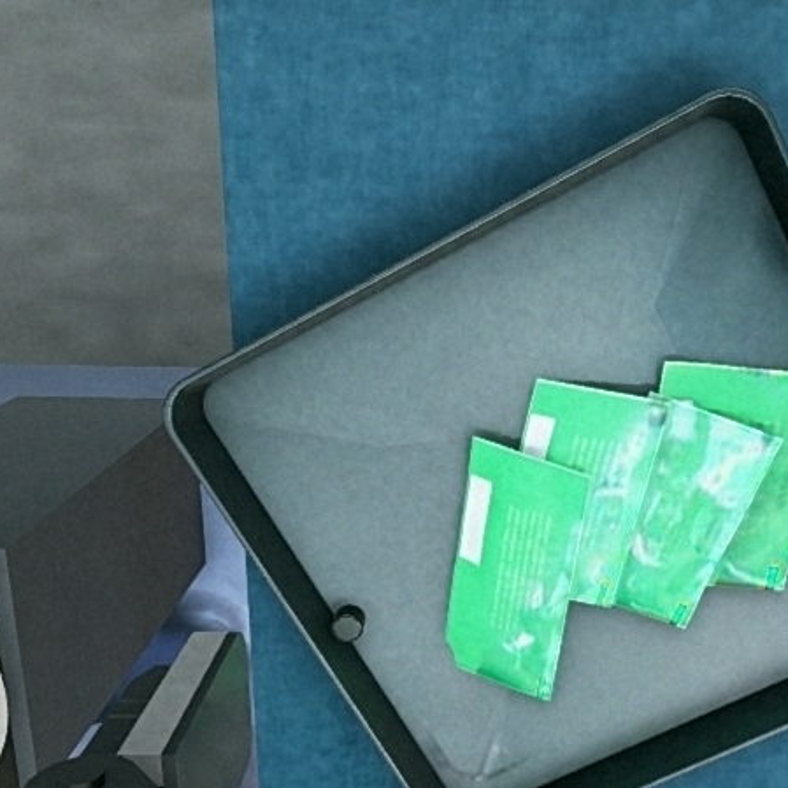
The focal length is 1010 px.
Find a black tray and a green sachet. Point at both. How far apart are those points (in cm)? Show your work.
Black tray: at (590, 262), depth ≈ 43.4 cm
Green sachet: at (530, 506), depth ≈ 45.8 cm
Gap in the image plane ≈ 10.7 cm
Depth gap = 45.8 - 43.4 = 2.4 cm
Straight-line distance = sqrt(gap in the image plane^2 + depth gap^2) = sqrt(10.7^2 + 2.4^2) = 11.0 cm
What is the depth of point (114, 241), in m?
1.15
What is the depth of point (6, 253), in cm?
115.7
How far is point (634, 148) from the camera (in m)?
0.40
